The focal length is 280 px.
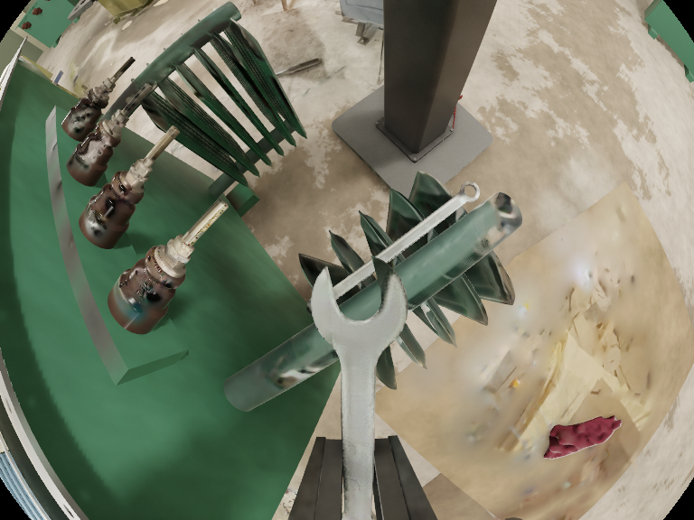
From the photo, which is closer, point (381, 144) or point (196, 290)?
point (196, 290)

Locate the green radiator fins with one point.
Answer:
(190, 113)

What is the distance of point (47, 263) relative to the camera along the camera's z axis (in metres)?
0.153

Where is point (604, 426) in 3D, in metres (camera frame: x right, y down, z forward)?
(1.117, 0.724, 0.703)

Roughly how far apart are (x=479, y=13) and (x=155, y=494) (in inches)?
28.56

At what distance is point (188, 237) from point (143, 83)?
0.407 meters

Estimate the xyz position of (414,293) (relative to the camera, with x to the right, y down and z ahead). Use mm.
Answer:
(63, 32, 259)

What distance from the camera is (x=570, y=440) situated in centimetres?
68.7

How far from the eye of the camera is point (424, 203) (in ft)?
1.209

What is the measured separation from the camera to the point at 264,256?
81.7 centimetres

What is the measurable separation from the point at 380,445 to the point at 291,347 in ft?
0.607

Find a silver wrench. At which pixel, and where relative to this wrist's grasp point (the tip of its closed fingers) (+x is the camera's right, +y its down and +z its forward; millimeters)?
(369, 346), offset (3, -59, -8)

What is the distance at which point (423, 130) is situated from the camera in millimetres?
694

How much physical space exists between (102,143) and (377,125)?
82.0 centimetres

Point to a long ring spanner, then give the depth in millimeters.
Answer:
(401, 245), 276 millimeters

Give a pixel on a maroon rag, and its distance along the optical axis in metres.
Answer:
[576, 437], 0.724 metres

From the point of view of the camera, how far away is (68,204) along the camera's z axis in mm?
183

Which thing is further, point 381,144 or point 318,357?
point 381,144

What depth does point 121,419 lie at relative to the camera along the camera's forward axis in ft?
0.467

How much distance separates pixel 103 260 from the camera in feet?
0.658

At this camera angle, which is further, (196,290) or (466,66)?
(466,66)
